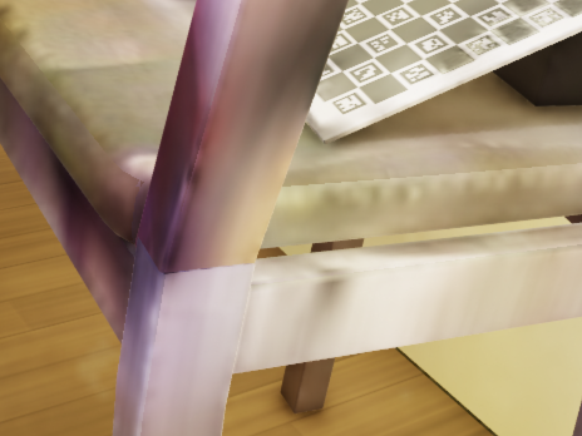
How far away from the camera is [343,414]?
42.84 inches

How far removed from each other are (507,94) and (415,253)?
0.14 meters

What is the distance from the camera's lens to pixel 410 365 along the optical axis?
46.36 inches

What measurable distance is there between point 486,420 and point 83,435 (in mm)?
396

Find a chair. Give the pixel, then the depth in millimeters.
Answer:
(183, 144), 402 millimeters

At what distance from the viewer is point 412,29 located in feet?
1.86

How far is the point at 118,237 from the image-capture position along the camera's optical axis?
0.49 metres

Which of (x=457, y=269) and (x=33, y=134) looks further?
(x=33, y=134)

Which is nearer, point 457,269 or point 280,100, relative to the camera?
point 280,100

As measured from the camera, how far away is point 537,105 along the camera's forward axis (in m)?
0.60

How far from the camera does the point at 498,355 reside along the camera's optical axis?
3.500ft

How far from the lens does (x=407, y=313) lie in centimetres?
52.7

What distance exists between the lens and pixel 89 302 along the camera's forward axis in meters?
1.17

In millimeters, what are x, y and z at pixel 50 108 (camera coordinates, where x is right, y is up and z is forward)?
(-115, 52, 520)

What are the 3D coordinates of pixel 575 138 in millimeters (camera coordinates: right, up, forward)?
(149, 42, 572)

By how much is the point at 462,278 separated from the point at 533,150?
7.7 centimetres

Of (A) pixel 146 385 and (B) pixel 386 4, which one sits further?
(B) pixel 386 4

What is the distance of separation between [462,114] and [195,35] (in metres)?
0.23
